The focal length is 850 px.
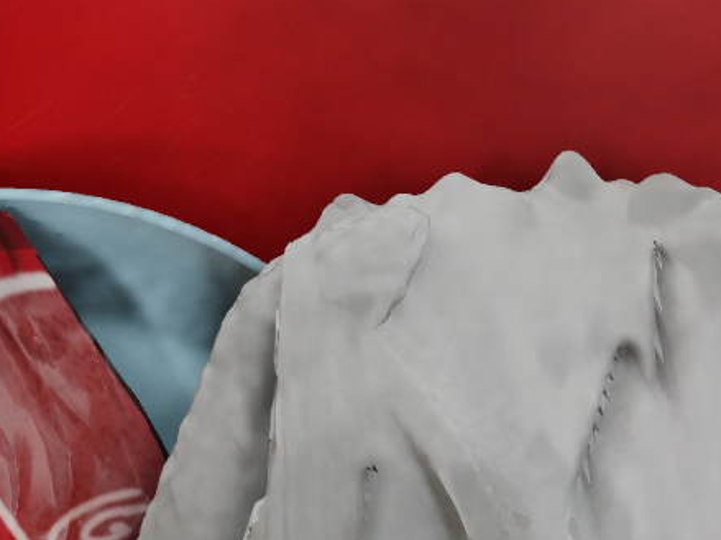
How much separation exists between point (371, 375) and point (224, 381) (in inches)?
0.92

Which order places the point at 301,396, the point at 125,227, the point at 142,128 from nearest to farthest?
the point at 301,396
the point at 125,227
the point at 142,128

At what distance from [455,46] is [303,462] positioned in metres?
0.09

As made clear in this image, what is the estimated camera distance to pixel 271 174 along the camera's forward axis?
172 millimetres

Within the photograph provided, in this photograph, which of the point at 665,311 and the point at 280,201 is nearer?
the point at 665,311

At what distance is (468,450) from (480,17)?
9.1 centimetres

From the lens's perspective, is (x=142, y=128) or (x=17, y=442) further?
(x=142, y=128)

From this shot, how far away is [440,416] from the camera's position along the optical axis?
0.13 m

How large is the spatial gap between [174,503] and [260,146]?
0.07 m

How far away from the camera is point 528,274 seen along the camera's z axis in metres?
0.14

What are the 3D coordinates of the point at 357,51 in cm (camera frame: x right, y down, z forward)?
(-0.1, -4.5, 17.6)

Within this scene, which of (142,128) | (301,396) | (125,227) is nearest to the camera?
(301,396)

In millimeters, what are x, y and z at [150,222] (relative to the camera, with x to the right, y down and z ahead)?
(-36, -8, 145)

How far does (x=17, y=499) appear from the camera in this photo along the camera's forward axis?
0.14 m

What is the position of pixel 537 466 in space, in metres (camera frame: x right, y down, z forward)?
(0.029, 0.032, 0.137)

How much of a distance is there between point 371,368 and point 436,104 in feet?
0.21

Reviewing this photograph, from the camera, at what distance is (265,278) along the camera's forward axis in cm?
13.5

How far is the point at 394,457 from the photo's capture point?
131 millimetres

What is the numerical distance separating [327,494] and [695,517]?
2.37 inches

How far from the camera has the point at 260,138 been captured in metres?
0.17

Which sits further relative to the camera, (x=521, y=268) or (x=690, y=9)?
(x=690, y=9)

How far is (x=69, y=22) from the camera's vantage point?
0.606ft

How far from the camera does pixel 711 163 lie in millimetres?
163
